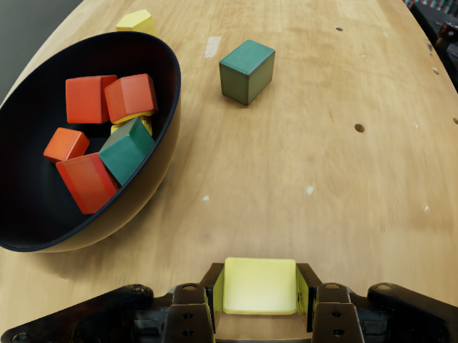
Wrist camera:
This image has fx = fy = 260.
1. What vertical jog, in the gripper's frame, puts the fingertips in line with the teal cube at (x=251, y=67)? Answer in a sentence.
Viewed through the wrist-mounted camera, the teal cube at (x=251, y=67) is displaced vertically from the gripper's boresight by 13.8 centimeters up.
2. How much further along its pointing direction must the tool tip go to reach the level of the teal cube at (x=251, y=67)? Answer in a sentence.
In the pointing direction, the distance still to close between the jaws and the teal cube at (x=251, y=67) is 4.4 centimeters.
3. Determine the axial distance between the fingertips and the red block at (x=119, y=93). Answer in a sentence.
Depth-wise, along the approach, the red block at (x=119, y=93) lies in front of the fingers by 2.1 centimeters.
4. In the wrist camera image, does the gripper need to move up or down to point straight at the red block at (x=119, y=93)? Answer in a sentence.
To be aimed dead at the red block at (x=119, y=93), I should move in my camera view up.
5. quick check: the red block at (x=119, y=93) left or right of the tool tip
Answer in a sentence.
Horizontally, the red block at (x=119, y=93) is offset from the gripper to the left.
